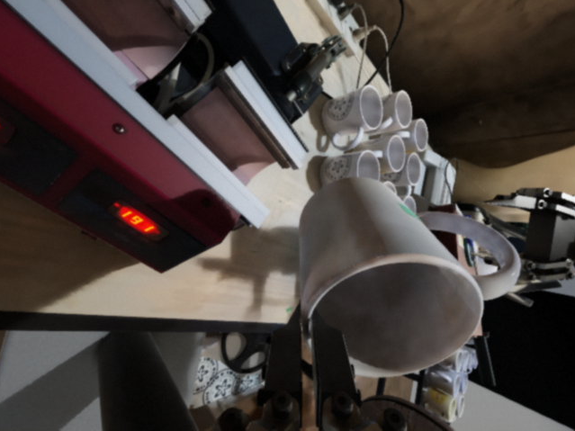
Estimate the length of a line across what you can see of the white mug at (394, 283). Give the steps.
Real size ~ 11.7 cm
Edges: (357, 376), (423, 212)
Size in the image = sqrt((423 - 357)**2 + (376 - 212)**2) = 177 px
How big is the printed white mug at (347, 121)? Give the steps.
Real size ~ 12.3 cm
Edges: (326, 130), (382, 107)
Size in the image = sqrt((382 - 326)**2 + (130 - 107)**2) = 61 px
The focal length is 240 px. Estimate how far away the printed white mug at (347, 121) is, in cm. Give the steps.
Distance from the camera = focal length * real size / size in the image = 240 * 12.3 / 61 = 48.4 cm
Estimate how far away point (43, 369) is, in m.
0.586
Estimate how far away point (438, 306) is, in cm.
13.8
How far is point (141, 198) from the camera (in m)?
0.197
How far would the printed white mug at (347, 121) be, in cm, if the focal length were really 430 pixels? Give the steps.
Distance from the camera = focal length * real size / size in the image = 430 * 12.3 / 61 = 86.7 cm
